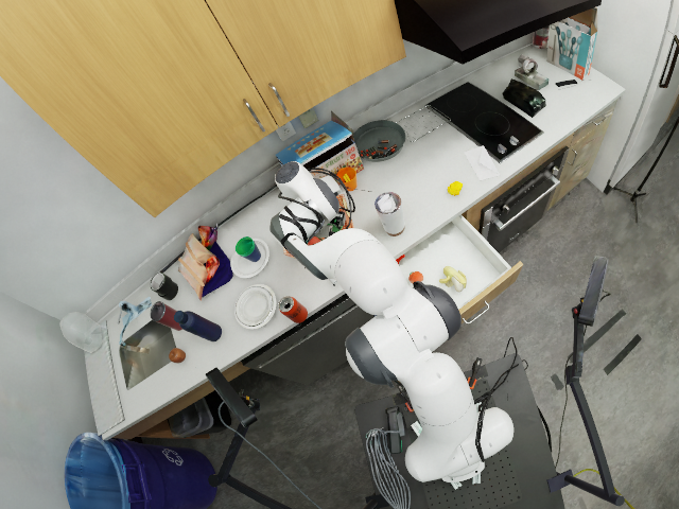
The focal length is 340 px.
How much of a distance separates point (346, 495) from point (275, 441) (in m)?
0.535

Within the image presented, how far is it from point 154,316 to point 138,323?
11.85 inches

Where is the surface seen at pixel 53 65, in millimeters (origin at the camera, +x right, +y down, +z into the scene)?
(-601, -398, 456)

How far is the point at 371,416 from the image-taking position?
1.075m

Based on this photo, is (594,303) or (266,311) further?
(266,311)

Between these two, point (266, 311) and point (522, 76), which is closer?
point (266, 311)

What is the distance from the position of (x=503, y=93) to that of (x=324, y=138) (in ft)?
2.922

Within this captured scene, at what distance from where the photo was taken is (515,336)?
1.702 meters

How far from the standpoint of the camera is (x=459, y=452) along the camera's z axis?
595 mm

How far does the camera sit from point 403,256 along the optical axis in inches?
52.71

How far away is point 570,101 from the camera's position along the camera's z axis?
126.7 centimetres

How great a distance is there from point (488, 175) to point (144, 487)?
2034 mm

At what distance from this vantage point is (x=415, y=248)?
1348mm

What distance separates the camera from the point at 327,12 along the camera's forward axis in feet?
2.303

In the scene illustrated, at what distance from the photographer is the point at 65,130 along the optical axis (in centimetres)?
57.3

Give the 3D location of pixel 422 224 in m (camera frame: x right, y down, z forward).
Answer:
(0.301, -0.109, 1.205)

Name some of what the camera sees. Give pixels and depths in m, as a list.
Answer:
- oven door (519, 224): 1.652 m
- fridge door (648, 109): 1.170 m
- dark grey round dish (363, 136): 1.487 m

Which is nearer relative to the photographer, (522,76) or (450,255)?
(450,255)
